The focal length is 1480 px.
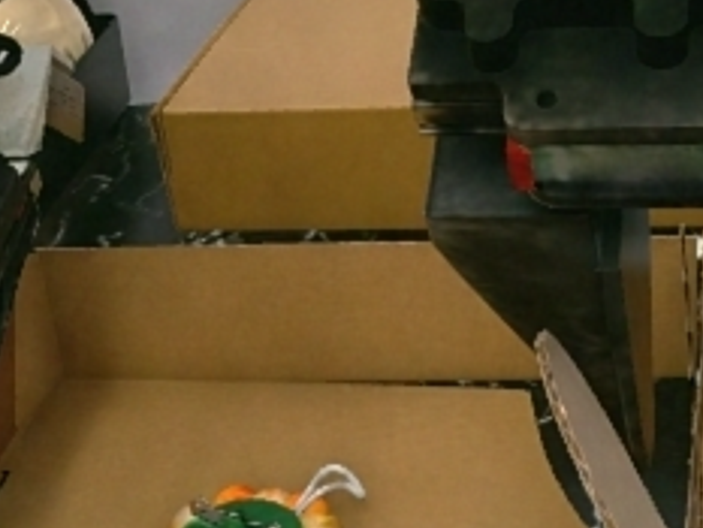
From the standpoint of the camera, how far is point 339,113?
670 mm

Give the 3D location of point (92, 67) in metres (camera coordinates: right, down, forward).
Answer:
(-0.140, -0.105, 0.807)

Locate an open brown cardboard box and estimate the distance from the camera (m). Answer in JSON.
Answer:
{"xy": [92, 357], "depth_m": 0.596}

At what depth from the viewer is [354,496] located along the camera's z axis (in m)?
0.521

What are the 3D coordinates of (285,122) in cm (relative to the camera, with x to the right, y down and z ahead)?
(-3.0, -6.4, 67.9)

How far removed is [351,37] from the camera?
738 mm

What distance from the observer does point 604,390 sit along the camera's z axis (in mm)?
220

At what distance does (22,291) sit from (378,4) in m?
0.285

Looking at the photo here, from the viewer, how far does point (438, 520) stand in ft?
1.657

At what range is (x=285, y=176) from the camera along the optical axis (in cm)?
69.2

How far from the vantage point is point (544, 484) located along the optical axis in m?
0.516

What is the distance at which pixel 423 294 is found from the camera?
561 mm
